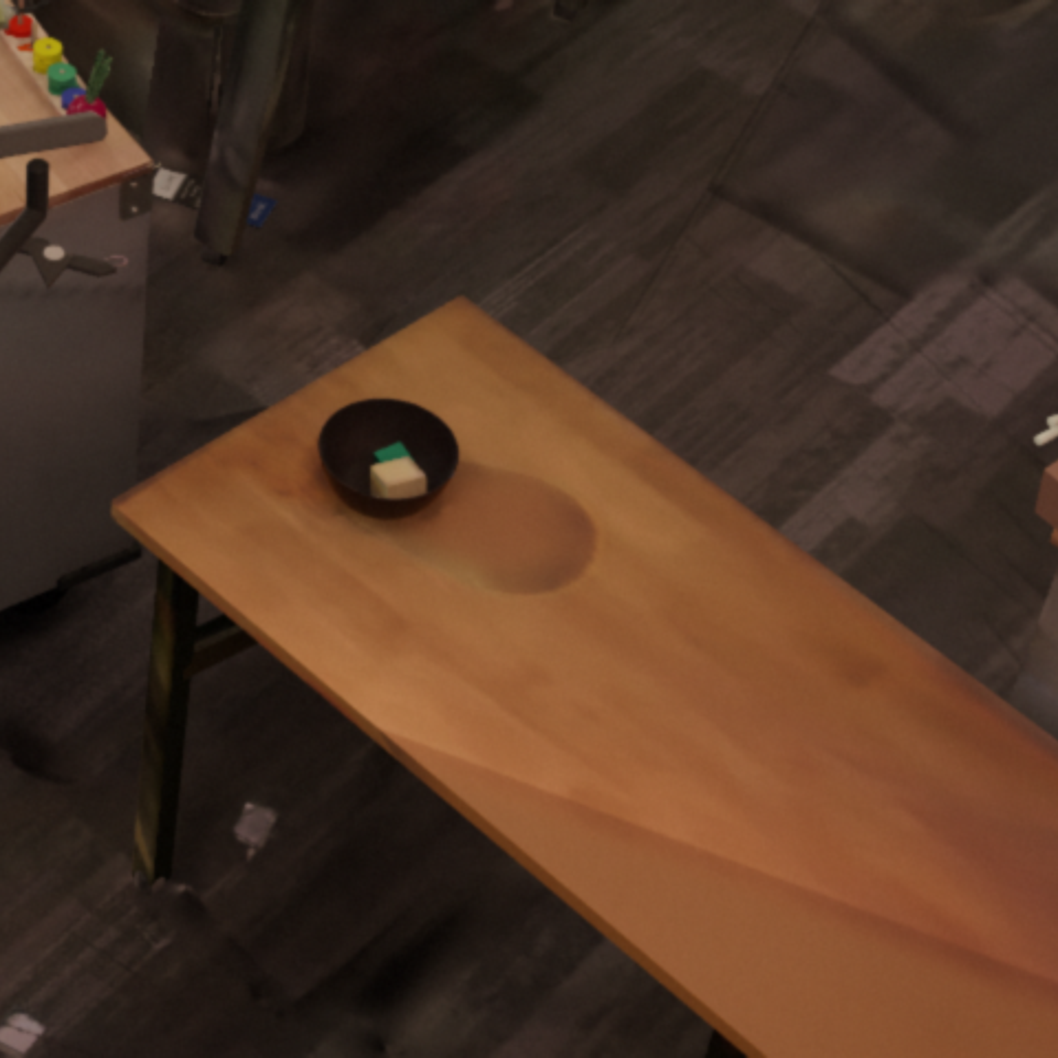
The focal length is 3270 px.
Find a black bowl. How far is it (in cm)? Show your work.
Pixel: (402, 422)
Edge pixels: (319, 459), (458, 459)
Size in the image = 458 − 319 = 139 px
Real size ≈ 16.8 cm
Distance = focal length × real size ÷ size in the image = 3270 × 16.8 ÷ 139 = 395.2 cm
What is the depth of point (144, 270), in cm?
426.4
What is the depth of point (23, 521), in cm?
447.0
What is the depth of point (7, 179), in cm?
408.4
